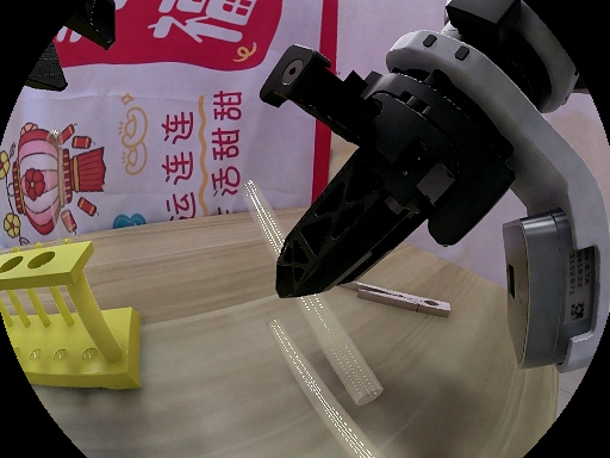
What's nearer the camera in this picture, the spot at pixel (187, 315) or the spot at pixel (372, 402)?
The spot at pixel (372, 402)

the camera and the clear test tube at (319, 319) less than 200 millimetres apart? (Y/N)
Y

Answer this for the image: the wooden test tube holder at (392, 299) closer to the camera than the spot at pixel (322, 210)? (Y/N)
N

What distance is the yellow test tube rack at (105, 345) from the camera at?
82 millimetres

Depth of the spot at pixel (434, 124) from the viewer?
42 millimetres

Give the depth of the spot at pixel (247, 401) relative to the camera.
103 millimetres

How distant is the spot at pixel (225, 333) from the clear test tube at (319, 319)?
106 millimetres

